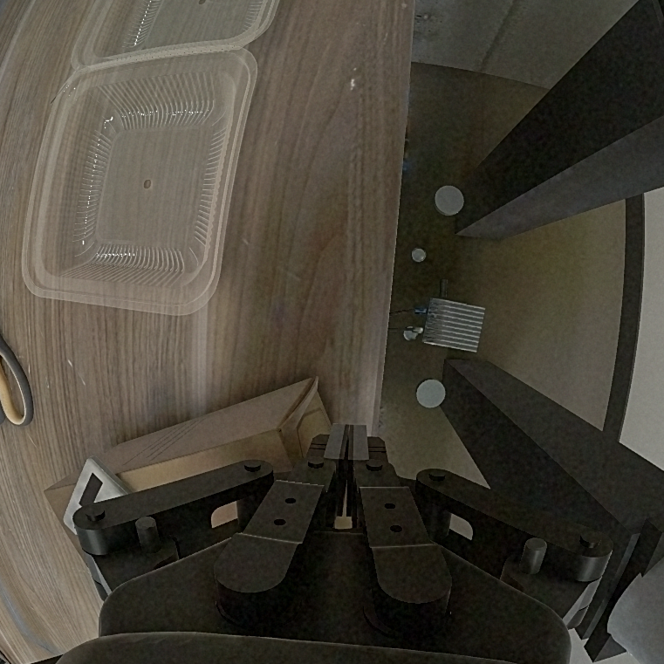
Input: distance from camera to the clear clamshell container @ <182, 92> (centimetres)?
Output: 19.5 centimetres.
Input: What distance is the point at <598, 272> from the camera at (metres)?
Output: 0.998 metres.
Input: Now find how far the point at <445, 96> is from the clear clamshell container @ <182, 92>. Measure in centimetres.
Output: 106.4 centimetres.
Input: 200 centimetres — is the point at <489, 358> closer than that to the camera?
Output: Yes.
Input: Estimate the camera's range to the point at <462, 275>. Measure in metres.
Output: 1.042 metres.
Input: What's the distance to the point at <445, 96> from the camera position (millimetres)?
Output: 983 millimetres.
